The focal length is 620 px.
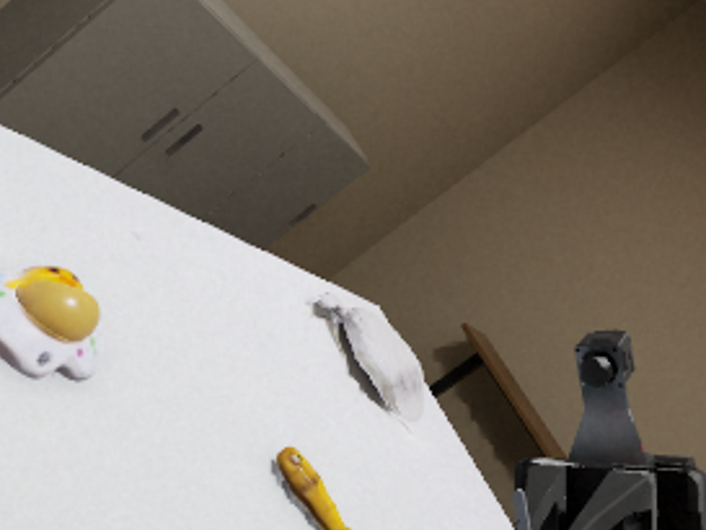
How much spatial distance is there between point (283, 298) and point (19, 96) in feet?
4.767

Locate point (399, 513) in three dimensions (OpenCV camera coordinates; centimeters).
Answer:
(4.5, 22.1, 53.4)

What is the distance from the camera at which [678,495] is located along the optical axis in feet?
0.921

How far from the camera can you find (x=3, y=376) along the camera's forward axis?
12.33 inches

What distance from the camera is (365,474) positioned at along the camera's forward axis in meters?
0.533

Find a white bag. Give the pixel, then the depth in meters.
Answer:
(389, 347), 0.670 meters

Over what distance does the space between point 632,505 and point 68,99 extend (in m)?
1.905

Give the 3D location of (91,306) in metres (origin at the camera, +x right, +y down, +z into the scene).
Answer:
(-0.122, 0.023, 0.338)

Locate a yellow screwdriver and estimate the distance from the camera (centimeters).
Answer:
[298,471], 41.6 centimeters

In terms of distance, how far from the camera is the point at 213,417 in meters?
0.416

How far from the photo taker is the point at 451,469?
0.724m

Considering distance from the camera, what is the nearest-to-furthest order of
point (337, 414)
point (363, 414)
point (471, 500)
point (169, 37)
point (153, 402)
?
point (153, 402) → point (337, 414) → point (363, 414) → point (471, 500) → point (169, 37)

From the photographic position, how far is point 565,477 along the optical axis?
0.299 meters

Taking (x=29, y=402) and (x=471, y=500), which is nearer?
(x=29, y=402)

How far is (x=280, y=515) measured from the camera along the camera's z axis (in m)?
0.398

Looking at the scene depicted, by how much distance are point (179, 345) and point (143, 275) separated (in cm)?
5.9

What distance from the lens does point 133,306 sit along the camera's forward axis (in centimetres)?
43.3

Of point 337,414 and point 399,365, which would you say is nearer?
point 337,414

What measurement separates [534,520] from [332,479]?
0.799ft
